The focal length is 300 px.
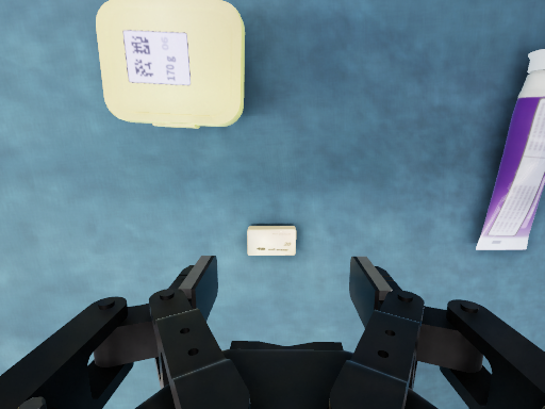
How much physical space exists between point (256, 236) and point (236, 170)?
0.06 meters

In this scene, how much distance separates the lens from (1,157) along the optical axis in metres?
0.26

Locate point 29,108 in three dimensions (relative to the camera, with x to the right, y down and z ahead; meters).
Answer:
(-0.210, -0.083, 0.255)

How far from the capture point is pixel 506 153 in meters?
0.25

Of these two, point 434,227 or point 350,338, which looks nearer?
point 434,227

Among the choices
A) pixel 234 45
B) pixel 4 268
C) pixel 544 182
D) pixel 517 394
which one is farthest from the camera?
pixel 4 268

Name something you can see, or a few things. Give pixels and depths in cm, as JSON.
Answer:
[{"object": "purple toothpaste tube", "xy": [510, 199], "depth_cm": 24.5}, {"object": "small cream eraser block", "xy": [262, 243], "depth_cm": 26.4}]

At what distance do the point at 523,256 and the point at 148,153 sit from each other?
0.36 meters

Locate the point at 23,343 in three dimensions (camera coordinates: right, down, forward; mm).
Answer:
(-254, 142, 302)

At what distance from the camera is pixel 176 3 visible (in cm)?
17.6

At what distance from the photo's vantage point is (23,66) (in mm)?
248

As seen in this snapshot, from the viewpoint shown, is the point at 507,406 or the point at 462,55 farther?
the point at 462,55

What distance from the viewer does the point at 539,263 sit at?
11.14 inches

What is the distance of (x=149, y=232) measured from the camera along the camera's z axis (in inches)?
10.93

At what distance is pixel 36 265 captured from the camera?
28.5 centimetres

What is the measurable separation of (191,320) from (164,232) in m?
0.21

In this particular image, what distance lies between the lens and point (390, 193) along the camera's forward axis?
0.884 feet

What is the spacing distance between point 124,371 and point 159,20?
0.608ft
